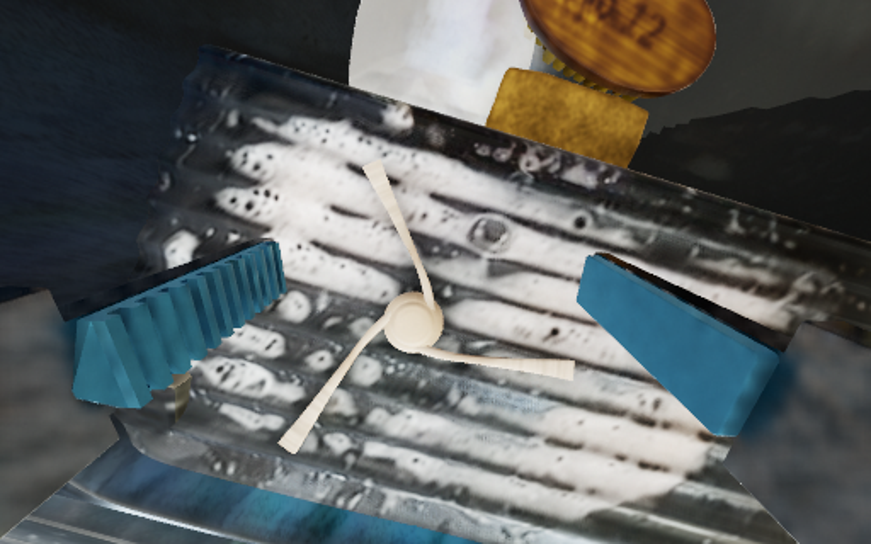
To aim straight at the spot at pixel x=429, y=376, how far up or down in the end effector's frame should the gripper travel? Tell me briefly.
Answer: Shift 70 mm down to line up.
To aim straight at the cream robot side brush @ x=426, y=322, how far up or down in the end effector's frame should the gripper travel? Tell me briefly.
Answer: Shift 37 mm down to line up.
To aim straight at the spot at pixel x=262, y=405, how far up or down in the end effector's frame should the gripper travel? Tell me briefly.
Answer: Shift 79 mm down to line up.
To aim straight at the spot at pixel x=618, y=473, how far up or down in the end effector's frame should the gripper travel? Tell me briefly.
Answer: Shift 117 mm down to line up.
Is the spot at pixel x=618, y=473 leftwards compared to the claw? Reply YES or NO.
Answer: NO
